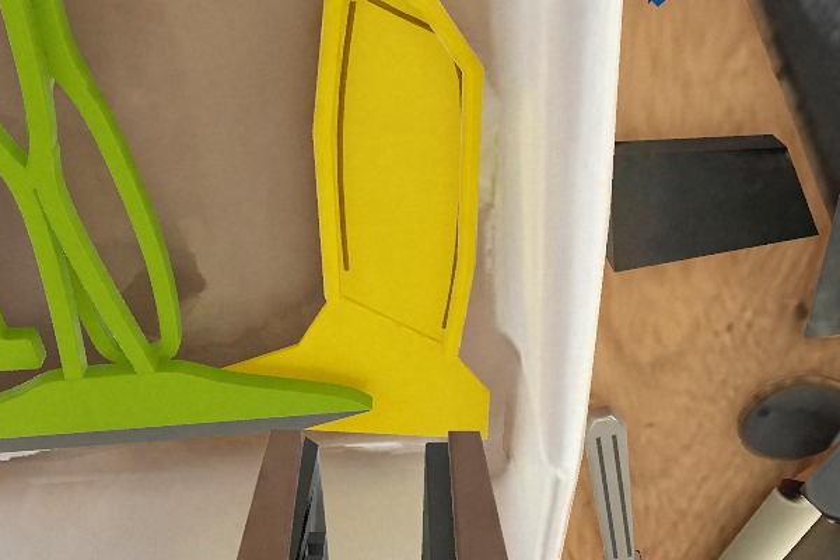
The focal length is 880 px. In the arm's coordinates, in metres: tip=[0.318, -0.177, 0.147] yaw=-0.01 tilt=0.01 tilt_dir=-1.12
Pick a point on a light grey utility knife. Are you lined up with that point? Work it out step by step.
Light grey utility knife: at (608, 490)
Where the gripper would land: (380, 61)
Gap right in the picture ≈ 0.090 m
Gap up in the picture ≈ -0.180 m
Picture right, in the arm's axes = (cos(yaw), sin(yaw)) = (cos(-0.01), sin(-0.01)) = (1.000, -0.010)
Picture up, in the arm's axes = (-sin(yaw), cos(yaw)) = (0.010, 1.000)
Move = gap right × picture right + gap up × picture up = 0.090 × (1.000, -0.010) + (-0.180) × (0.010, 1.000) = (0.088, -0.181) m
New position = tip + move = (0.318, -0.177) + (0.088, -0.181) = (0.406, -0.358) m
Distance to move = √(0.088² + (-0.181)²) = 0.201 m
Lined up (within 0.02 m)? 0.201 ≥ 0.02, so no
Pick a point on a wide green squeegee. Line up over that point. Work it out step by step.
Wide green squeegee: at (74, 402)
Where the gripper would land: (380, 61)
Gap right in the picture ≈ -0.107 m
Gap up in the picture ≈ -0.120 m
Picture right, in the arm's axes = (cos(yaw), sin(yaw)) = (cos(-0.01), sin(-0.01)) = (1.000, -0.010)
Picture up, in the arm's axes = (-sin(yaw), cos(yaw)) = (0.010, 1.000)
Move = gap right × picture right + gap up × picture up = -0.107 × (1.000, -0.010) + (-0.120) × (0.010, 1.000) = (-0.108, -0.119) m
New position = tip + move = (0.318, -0.177) + (-0.108, -0.119) = (0.210, -0.296) m
Distance to move = √((-0.108)² + (-0.119)²) = 0.161 m
Already lined up (within 0.02 m)? 0.161 ≥ 0.02, so no
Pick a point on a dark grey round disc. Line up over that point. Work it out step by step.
Dark grey round disc: at (807, 409)
Where the gripper would land: (380, 61)
Gap right in the picture ≈ 0.158 m
Gap up in the picture ≈ -0.138 m
Picture right, in the arm's axes = (cos(yaw), sin(yaw)) = (cos(-0.01), sin(-0.01)) = (1.000, -0.010)
Picture up, in the arm's axes = (-sin(yaw), cos(yaw)) = (0.010, 1.000)
Move = gap right × picture right + gap up × picture up = 0.158 × (1.000, -0.010) + (-0.138) × (0.010, 1.000) = (0.157, -0.140) m
New position = tip + move = (0.318, -0.177) + (0.157, -0.140) = (0.475, -0.317) m
Distance to move = √(0.157² + (-0.140)²) = 0.210 m
Already lined up (within 0.02 m)? 0.210 ≥ 0.02, so no
